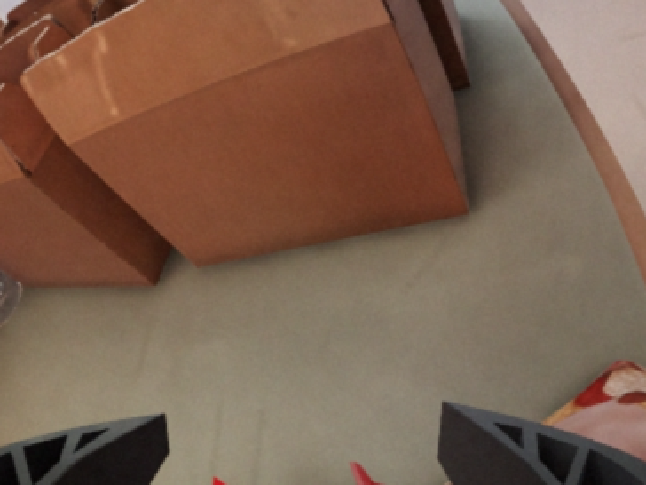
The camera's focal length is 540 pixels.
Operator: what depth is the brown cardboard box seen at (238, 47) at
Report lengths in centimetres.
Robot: 23.5cm
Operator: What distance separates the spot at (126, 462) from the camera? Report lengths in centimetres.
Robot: 9.7cm
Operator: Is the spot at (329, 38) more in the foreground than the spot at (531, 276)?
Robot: Yes
